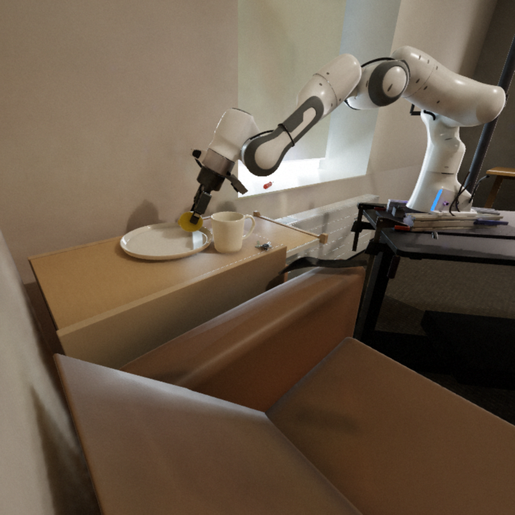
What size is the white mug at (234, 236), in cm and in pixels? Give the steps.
Physical span ≈ 12.0 cm
Edge pixels: (231, 212), (237, 251)
Span in the image = sqrt((237 - 231)^2 + (251 - 212)^2) = 39 px
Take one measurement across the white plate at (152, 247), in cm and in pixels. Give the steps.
Physical span ≈ 25.8 cm
Edge pixels: (120, 243), (212, 238)
Span in the image = sqrt((212 - 120)^2 + (243 - 238)^2) = 92 px
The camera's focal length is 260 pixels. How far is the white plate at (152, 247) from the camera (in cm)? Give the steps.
Distance = focal length * physical span / span in the image = 260 * 25.8 / 92 = 72.9 cm
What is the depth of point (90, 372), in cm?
27.2
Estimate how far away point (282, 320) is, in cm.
55.7
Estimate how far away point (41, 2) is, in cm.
62.1
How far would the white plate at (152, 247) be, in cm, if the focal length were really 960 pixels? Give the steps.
Distance = focal length * physical span / span in the image = 960 * 25.8 / 92 = 269.2 cm
